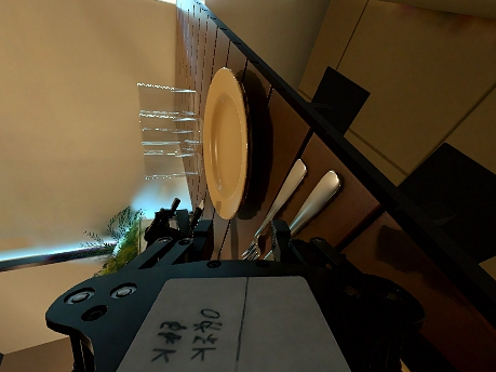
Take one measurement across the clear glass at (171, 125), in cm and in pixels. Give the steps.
Real span ~ 7.0 cm
Edges: (171, 115), (171, 144)
Span in pixels = 144 - 115 = 29 px
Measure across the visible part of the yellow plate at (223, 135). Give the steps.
Real span ~ 21.7 cm
Edges: (225, 68), (225, 219)
Span in pixels = 219 - 68 = 151 px
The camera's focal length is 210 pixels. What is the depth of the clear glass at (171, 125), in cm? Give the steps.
Depth = focal length * real span / span in pixels = 210 * 7.0 / 29 = 50.7 cm
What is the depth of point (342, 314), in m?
0.048
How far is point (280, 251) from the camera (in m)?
0.092
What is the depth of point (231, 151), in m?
0.336
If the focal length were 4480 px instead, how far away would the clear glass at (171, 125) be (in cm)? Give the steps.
Depth = focal length * real span / span in pixels = 4480 * 7.0 / 29 = 1081.4 cm
